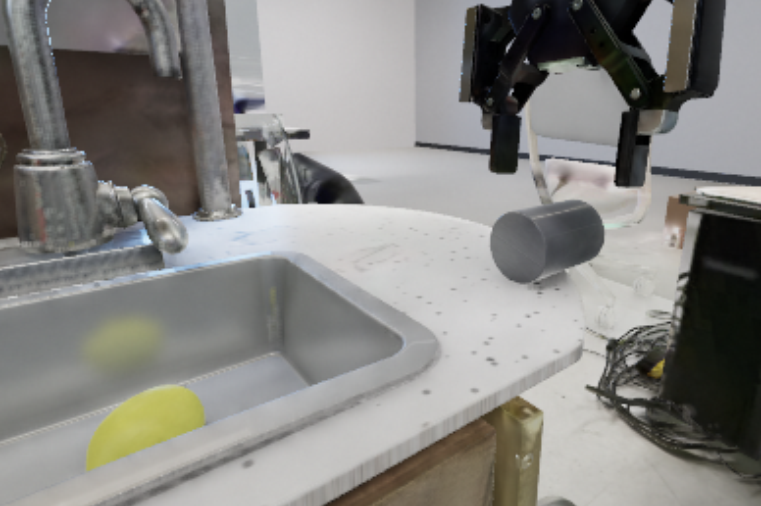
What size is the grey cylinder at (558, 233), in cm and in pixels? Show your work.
True size: about 7.4 cm
Edges: (492, 256), (602, 219)
Apparent size = sqrt((602 - 492)^2 + (256 - 219)^2) = 116 px
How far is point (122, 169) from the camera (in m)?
0.400
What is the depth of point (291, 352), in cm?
29.8
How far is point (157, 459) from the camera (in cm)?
12.5
